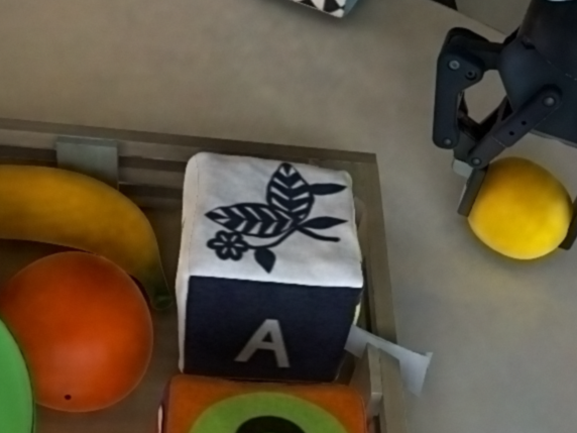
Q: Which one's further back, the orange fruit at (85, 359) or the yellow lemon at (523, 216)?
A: The yellow lemon
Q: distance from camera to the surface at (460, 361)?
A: 18.8 in
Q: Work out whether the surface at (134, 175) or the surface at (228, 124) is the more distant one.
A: The surface at (228, 124)
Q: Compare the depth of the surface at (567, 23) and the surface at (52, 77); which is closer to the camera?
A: The surface at (567, 23)
